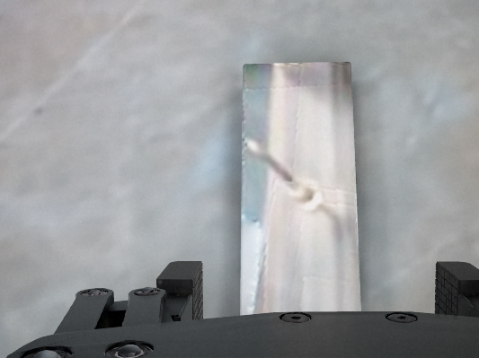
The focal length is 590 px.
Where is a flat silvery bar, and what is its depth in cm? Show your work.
Position in the image: (297, 173)
Edges: (241, 189), (355, 185)
Apparent span = √((355 − 241)² + (189 − 185)²) = 114 px
Real span ≈ 3.4 cm
Depth = focal length × real span ÷ apparent span = 590 × 3.4 ÷ 114 = 17.6 cm
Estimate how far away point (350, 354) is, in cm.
7.5
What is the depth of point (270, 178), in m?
0.18
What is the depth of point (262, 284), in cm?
16.3
